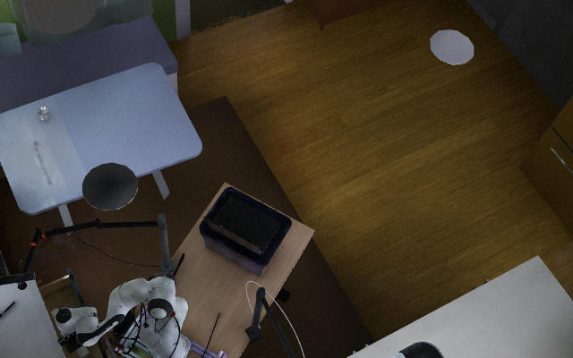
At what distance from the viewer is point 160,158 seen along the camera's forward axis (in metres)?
4.14

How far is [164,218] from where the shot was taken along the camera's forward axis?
3.25 m

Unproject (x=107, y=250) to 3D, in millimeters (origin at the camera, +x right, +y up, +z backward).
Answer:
(-1188, -473, -4611)

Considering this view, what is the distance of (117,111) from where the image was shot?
428.0 centimetres

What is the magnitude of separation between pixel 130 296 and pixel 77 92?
183.6 centimetres

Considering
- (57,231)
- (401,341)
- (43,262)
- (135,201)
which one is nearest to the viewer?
(57,231)

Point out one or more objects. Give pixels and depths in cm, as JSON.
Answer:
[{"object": "storage tub", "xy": [227, 251], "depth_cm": 372.9}]

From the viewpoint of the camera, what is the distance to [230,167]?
5.03 m

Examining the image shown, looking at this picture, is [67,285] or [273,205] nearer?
[67,285]

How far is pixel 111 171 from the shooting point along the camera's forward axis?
2.07 meters

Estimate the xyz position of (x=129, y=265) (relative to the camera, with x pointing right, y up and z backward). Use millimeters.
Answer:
(-1036, -570, -4572)

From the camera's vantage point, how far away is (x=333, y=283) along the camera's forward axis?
465.5 centimetres

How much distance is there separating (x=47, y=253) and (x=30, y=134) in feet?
2.83

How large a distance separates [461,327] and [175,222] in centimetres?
208.1

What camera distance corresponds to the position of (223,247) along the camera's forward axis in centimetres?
367.6

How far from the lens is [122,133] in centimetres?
420.3

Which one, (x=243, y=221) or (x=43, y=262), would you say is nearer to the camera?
(x=243, y=221)

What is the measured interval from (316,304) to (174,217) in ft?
3.76
